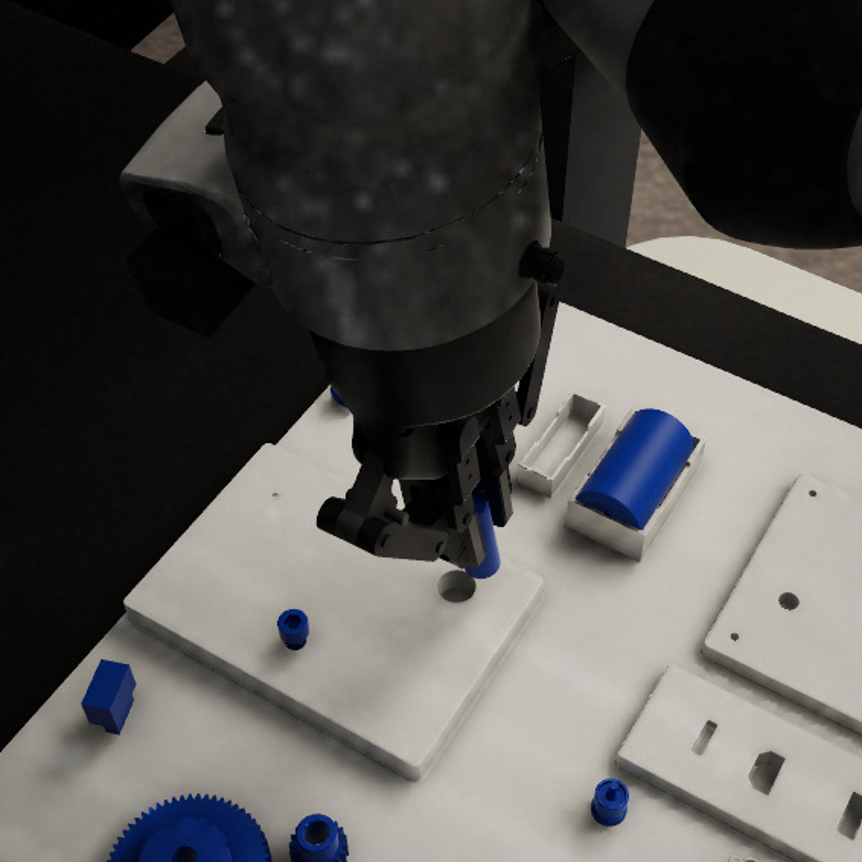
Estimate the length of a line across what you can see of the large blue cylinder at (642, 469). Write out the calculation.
Physical size ≈ 3.3 cm
Edge pixels: (609, 448), (669, 487)
Size in pixels = √((669 - 609)² + (487 - 448)²) = 72 px
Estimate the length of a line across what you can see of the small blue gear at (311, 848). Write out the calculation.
Physical size ≈ 2.3 cm
Edge pixels: (289, 848), (348, 848)
Size in pixels = 348 - 289 = 59 px
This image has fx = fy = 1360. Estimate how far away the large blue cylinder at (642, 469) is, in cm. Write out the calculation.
Distance from the camera = focal length × physical size / size in pixels = 1360 × 3.3 / 72 = 62.3 cm
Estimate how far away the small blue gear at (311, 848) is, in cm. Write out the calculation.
Distance from the camera = focal length × physical size / size in pixels = 1360 × 2.3 / 59 = 53.0 cm
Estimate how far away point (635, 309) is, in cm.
72.6
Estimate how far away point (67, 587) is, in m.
0.61
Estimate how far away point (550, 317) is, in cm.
51.0
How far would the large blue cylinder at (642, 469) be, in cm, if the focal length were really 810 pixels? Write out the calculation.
Distance from the camera = focal length × physical size / size in pixels = 810 × 3.3 / 72 = 37.1 cm
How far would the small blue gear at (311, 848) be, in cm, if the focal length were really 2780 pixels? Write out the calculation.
Distance from the camera = focal length × physical size / size in pixels = 2780 × 2.3 / 59 = 108.4 cm
